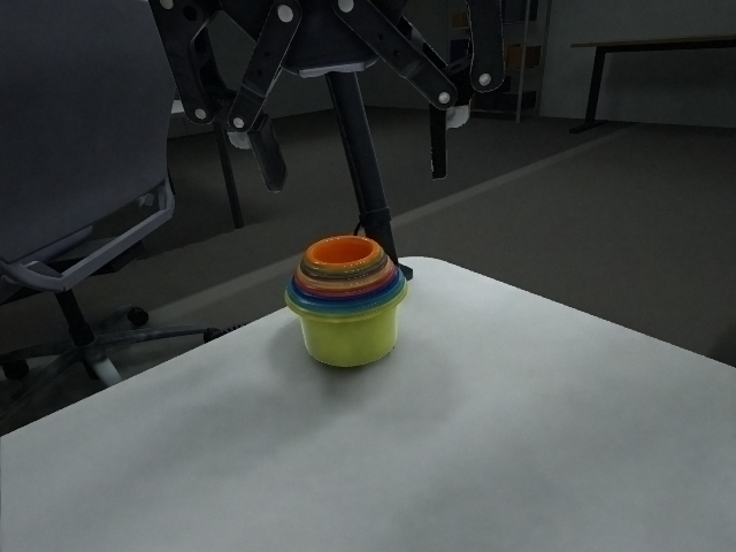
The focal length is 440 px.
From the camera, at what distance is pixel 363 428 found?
0.821 ft

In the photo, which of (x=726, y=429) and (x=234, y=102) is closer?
(x=234, y=102)

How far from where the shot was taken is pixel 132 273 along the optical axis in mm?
1915

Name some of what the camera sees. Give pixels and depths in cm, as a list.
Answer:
- small yellow stacking cup [342,286]: 27.0 cm
- dark blue stacking cup [369,294]: 27.4 cm
- red stacking cup [300,284]: 28.4 cm
- orange stacking cup [338,250]: 31.4 cm
- yellow-green stacking cup [359,330]: 28.3 cm
- purple stacking cup [384,261]: 28.8 cm

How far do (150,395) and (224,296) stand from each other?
1447 mm

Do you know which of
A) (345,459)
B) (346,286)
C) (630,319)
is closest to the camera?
(345,459)

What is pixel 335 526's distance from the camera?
0.656ft

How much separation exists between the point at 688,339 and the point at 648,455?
4.292 ft

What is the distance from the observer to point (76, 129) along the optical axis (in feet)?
2.715

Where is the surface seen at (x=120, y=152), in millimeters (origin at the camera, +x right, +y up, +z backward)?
(-557, 278, -983)

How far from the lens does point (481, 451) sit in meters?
0.231

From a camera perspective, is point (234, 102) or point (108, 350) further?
point (108, 350)

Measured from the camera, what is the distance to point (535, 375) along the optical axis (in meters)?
0.280

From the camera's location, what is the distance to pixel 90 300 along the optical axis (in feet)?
5.618

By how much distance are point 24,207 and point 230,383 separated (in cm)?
72.3

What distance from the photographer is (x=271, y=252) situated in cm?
201.9

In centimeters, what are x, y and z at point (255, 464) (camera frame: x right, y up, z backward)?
(-6.0, -10.0, -23.3)
